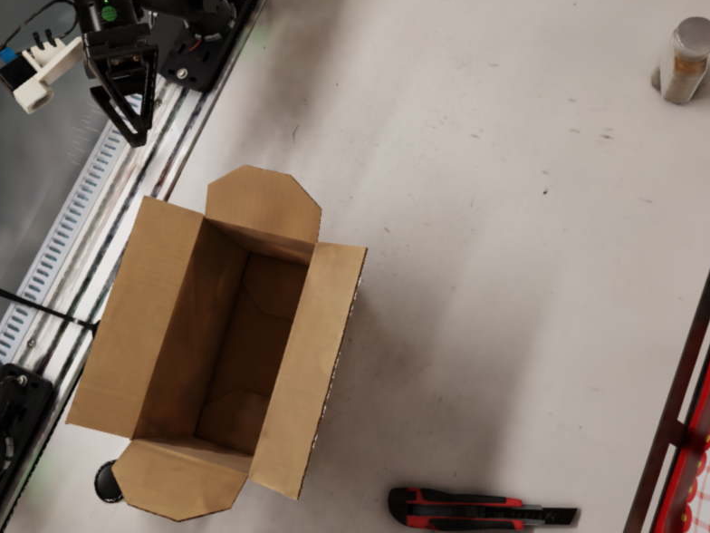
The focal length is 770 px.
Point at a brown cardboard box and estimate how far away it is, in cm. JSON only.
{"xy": [249, 276], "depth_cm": 93.4}
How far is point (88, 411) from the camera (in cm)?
73.7
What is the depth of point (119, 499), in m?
0.78
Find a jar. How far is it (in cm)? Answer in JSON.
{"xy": [676, 68], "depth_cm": 83.6}
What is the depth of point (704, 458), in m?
0.47
